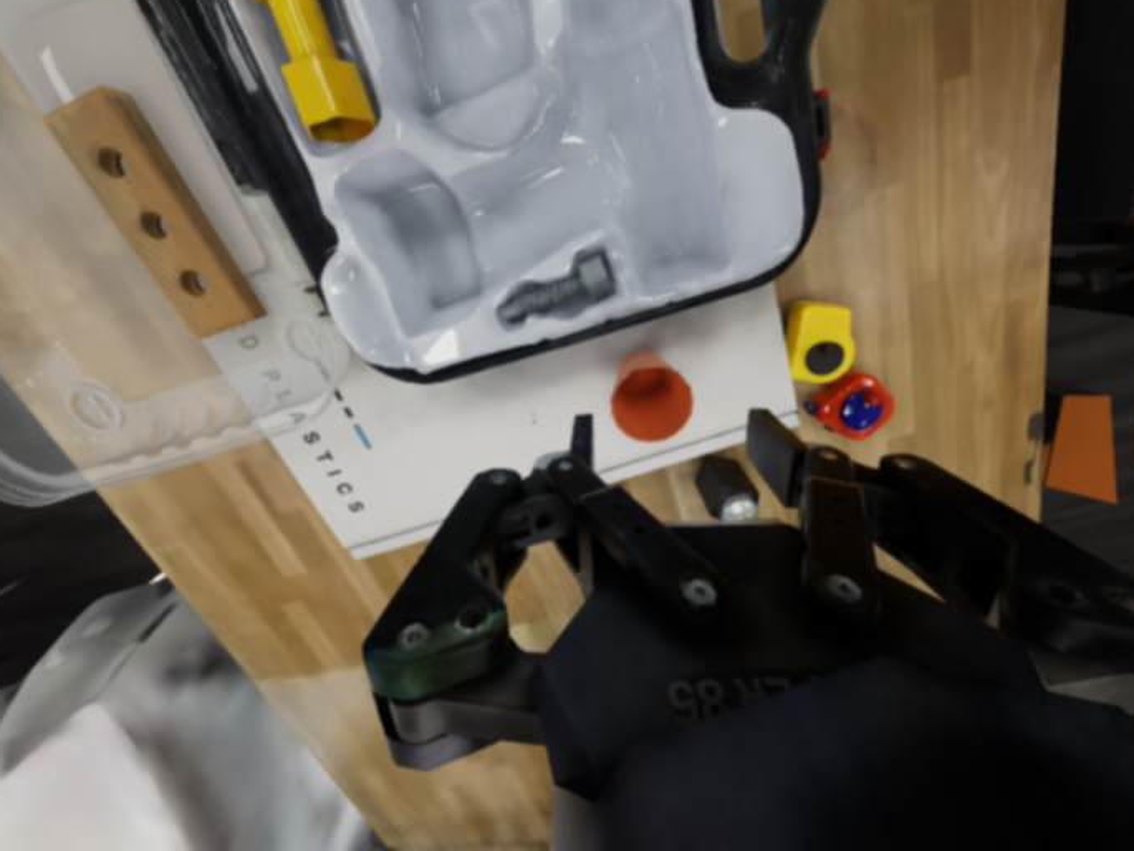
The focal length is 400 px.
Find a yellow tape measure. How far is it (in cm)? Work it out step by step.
Position in the image: (833, 346)
Edges: (820, 301), (820, 382)
Span in pixels = 382 − 301 = 81 px
Real span ≈ 6.8 cm
Depth = focal length × real span ÷ span in pixels = 400 × 6.8 ÷ 81 = 33.6 cm
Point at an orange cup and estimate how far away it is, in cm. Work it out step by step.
Position in the image: (644, 413)
Edges: (642, 441), (662, 359)
Span in pixels = √((662 − 642)² + (441 − 359)²) = 84 px
Real span ≈ 4.4 cm
Depth = focal length × real span ÷ span in pixels = 400 × 4.4 ÷ 84 = 21.0 cm
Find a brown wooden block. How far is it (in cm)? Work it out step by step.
Position in the image: (177, 259)
Edges: (122, 237), (190, 192)
Span in pixels = √((190 − 122)² + (237 − 192)²) = 82 px
Real span ≈ 4.1 cm
Depth = focal length × real span ÷ span in pixels = 400 × 4.1 ÷ 82 = 20.0 cm
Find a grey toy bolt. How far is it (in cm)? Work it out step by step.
Position in the image: (596, 278)
Edges: (501, 315), (607, 270)
Span in pixels = √((607 − 501)² + (315 − 270)²) = 115 px
Real span ≈ 5.2 cm
Depth = focal length × real span ÷ span in pixels = 400 × 5.2 ÷ 115 = 18.1 cm
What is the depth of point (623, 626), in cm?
7.1
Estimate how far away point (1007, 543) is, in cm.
8.5
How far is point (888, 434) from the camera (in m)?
0.388
